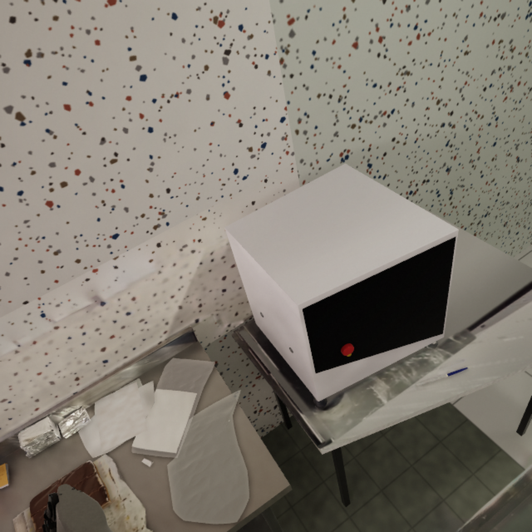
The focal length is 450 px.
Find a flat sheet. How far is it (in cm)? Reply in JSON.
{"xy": [187, 372], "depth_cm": 161.2}
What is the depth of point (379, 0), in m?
1.431
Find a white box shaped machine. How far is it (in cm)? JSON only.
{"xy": [317, 279], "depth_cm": 120.5}
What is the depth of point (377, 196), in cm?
140.3
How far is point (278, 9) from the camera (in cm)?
126.7
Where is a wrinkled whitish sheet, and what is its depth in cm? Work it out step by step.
Location: (206, 448)
Opposite edges: (202, 409), (212, 523)
Size in pixels = sqrt((212 - 202)^2 + (523 - 409)^2) = 114 px
Actual size ≈ 34.3 cm
Distance from the camera = focal length * actual size / size in pixels = 450 * 34.3 / 114 = 135.4 cm
